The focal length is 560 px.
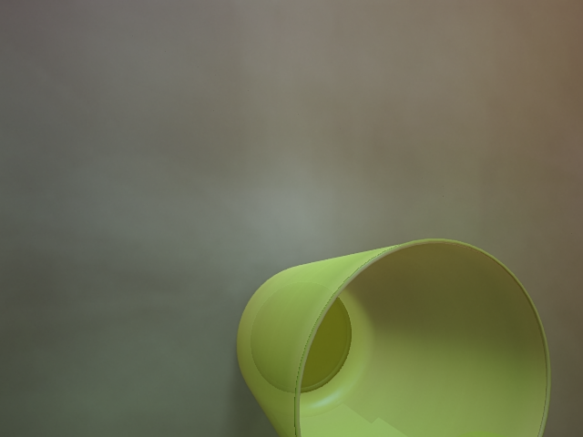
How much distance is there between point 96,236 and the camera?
19.1 cm

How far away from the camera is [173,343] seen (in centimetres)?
20.0

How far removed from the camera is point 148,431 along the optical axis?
0.643ft

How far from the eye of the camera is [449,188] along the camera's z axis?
0.248m

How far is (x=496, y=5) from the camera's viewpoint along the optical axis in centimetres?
26.2

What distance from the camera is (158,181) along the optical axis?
0.655 feet

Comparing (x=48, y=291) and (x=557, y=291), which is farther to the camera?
(x=557, y=291)

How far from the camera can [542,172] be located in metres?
0.270

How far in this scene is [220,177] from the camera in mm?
208

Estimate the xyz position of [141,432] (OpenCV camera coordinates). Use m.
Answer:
(-0.052, 0.074, 0.195)

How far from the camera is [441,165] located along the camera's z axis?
0.810ft

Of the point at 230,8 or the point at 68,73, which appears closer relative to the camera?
the point at 68,73

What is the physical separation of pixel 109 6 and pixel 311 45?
7.7cm

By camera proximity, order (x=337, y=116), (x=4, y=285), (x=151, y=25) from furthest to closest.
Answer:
(x=337, y=116), (x=151, y=25), (x=4, y=285)

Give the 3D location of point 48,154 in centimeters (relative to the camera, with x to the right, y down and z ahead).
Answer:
(-8.0, -2.1, 18.6)

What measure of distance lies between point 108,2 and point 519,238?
7.98 inches

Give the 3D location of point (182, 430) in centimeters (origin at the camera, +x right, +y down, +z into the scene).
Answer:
(-3.9, 7.6, 20.0)

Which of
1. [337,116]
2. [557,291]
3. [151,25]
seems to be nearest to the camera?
[151,25]

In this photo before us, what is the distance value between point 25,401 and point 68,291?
0.037 m

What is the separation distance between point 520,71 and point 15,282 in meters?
0.234

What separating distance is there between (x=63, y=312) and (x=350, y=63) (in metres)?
0.145

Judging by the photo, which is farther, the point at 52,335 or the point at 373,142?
the point at 373,142

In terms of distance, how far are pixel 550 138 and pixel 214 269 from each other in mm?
179
